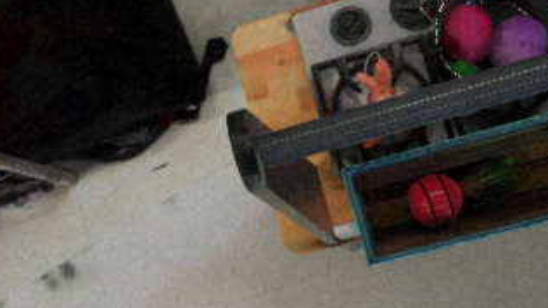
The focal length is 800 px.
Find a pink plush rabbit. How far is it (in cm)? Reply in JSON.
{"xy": [379, 90], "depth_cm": 90.6}
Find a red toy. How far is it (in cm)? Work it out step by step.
Position in the image: (443, 203)
Edges: (410, 206), (513, 179)
Apparent span = sqrt((513 - 410)**2 + (206 - 179)**2) = 106 px
Physical span ~ 10.2 cm
Distance = focal length * physical span / apparent span = 800 * 10.2 / 106 = 77.0 cm
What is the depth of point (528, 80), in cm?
44.4
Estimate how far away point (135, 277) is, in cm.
158.9
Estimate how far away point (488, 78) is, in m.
0.449
